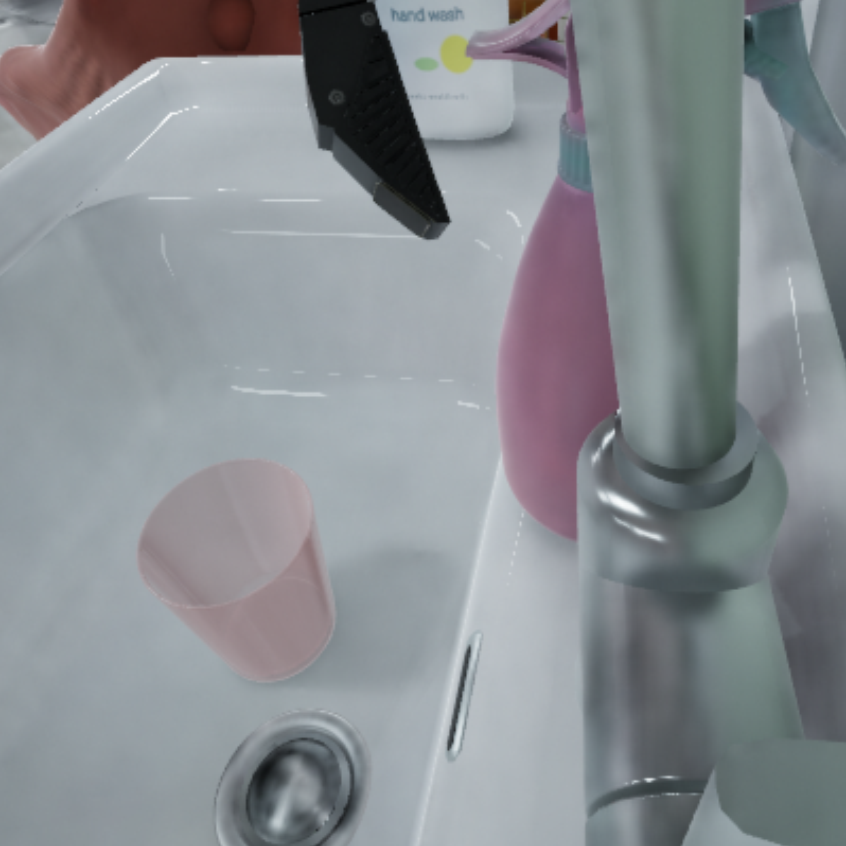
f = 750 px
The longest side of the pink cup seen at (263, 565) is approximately 11.1 centimeters.
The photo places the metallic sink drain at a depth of 33.6 centimeters.
